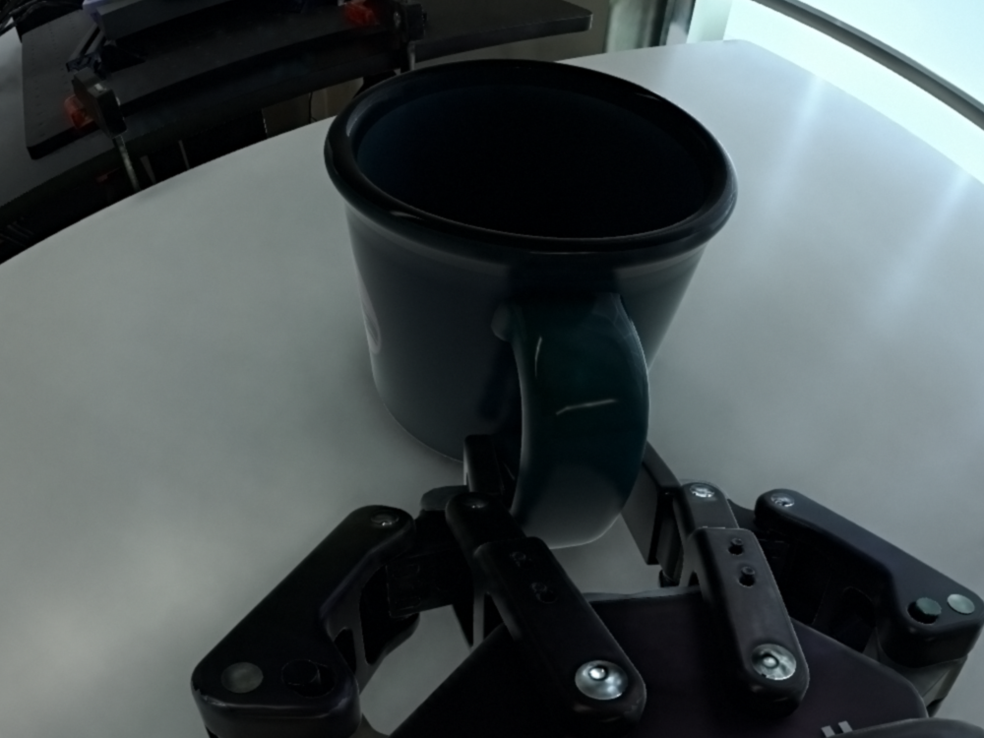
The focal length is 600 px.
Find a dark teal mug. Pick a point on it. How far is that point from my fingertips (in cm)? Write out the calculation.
Where the fingertips would meet: pixel (552, 463), depth ≈ 17.0 cm
Dark teal mug: pixel (467, 202), depth ≈ 20.2 cm
Ahead = object depth - fingertip depth = 20.2 - 17.0 = 3.2 cm
Right of the fingertips ≈ -2.4 cm
Down from the fingertips ≈ -8.9 cm
Straight-line distance = √(ahead² + right² + down²) = √(3.2² + (-2.4)² + (-8.9)²) = 9.8 cm
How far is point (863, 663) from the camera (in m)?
0.073
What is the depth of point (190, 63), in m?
0.336
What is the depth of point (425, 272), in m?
0.124
